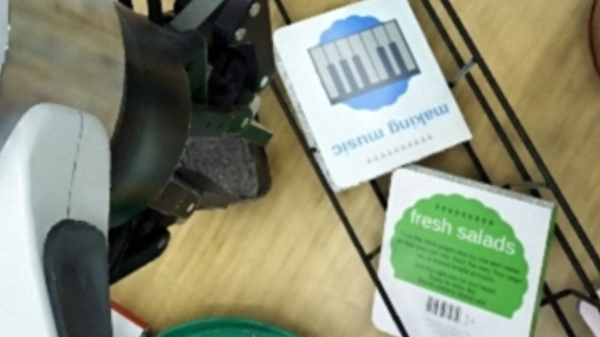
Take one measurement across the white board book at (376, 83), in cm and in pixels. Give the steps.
Real size ~ 9.0 cm
Edge pixels: (298, 116), (434, 59)
Size in pixels = sqrt((434 - 298)**2 + (116 - 59)**2) = 147 px
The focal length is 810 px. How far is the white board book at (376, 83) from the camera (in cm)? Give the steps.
Distance = focal length * real size / size in pixels = 810 * 9.0 / 147 = 49.6 cm
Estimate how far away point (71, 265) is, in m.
0.172
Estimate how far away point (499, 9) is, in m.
0.488
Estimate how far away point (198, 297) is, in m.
0.508
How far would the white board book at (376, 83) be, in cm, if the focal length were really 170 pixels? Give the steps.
Distance = focal length * real size / size in pixels = 170 * 9.0 / 147 = 10.4 cm
